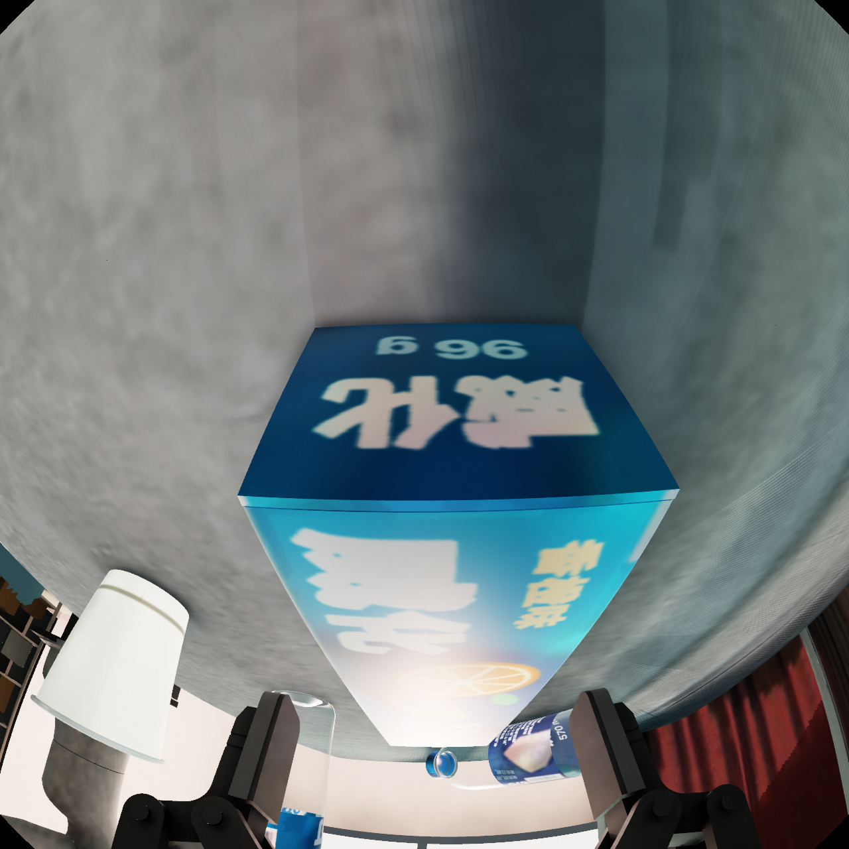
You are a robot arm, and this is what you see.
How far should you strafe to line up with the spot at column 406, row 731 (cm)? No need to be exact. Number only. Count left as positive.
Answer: +1
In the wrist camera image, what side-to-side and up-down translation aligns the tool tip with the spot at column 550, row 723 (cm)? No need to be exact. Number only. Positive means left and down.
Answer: (-11, +22)
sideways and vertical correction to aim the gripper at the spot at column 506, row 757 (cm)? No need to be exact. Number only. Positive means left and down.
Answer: (-7, +26)
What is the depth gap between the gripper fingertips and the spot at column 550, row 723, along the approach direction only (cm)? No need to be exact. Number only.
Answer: 11
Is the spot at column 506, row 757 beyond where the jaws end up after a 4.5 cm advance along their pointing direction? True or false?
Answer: true
